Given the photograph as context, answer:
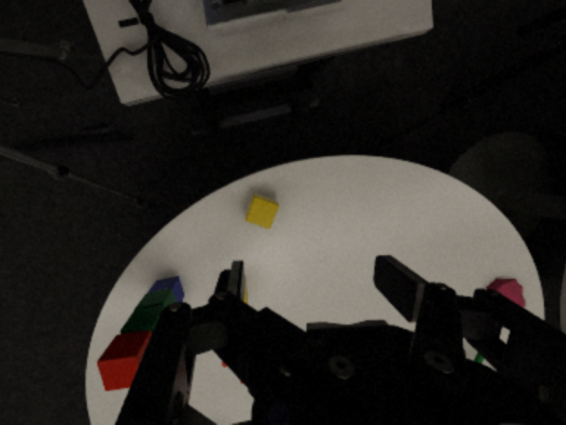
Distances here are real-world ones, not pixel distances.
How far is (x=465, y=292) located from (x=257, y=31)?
748 millimetres

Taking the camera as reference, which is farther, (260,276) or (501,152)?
(501,152)

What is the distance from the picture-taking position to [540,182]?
1466mm

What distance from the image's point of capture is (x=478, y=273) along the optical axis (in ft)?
2.002

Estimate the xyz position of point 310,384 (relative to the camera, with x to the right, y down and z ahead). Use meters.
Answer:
(0.007, 0.048, 0.066)

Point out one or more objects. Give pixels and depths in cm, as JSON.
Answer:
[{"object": "green cube", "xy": [162, 294], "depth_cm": 40.8}]

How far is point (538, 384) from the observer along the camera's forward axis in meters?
0.086

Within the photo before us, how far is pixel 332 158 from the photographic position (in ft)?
1.579

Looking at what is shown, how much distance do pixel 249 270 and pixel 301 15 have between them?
1.634 ft

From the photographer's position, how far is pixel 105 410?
20.49 inches

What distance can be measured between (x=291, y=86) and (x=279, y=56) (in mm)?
637

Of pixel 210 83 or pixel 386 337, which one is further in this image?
pixel 210 83

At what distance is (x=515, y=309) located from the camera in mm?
101

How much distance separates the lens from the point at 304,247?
0.514m

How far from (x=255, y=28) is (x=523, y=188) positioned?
1.764m

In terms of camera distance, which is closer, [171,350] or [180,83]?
[171,350]

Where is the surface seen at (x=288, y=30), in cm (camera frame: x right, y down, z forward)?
(0.6, -32.9, 42.6)

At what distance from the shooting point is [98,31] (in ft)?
1.223
